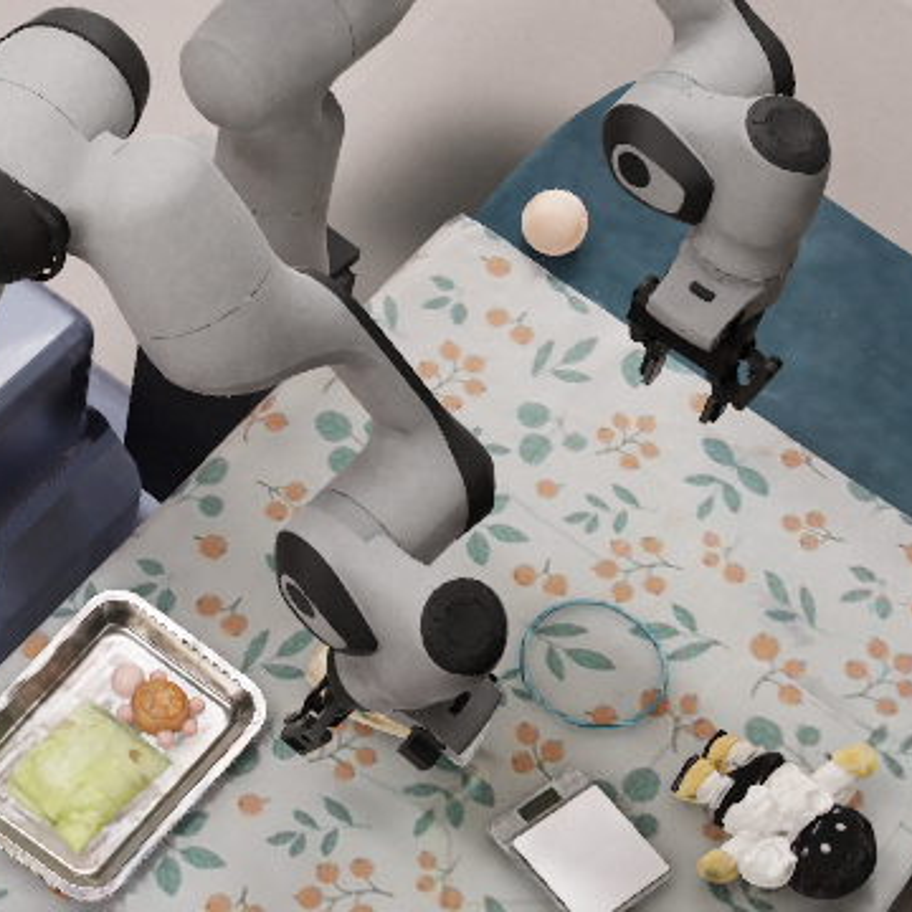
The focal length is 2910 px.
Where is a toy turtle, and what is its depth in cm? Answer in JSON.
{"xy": [163, 713], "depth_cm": 243.2}
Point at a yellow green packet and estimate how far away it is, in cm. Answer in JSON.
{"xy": [74, 779], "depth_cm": 239.9}
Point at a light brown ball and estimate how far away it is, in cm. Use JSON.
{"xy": [558, 216], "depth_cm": 278.0}
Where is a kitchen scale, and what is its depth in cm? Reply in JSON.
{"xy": [558, 829], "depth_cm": 244.4}
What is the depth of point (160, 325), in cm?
193.3
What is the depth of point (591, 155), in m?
2.911
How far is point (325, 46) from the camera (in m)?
2.427
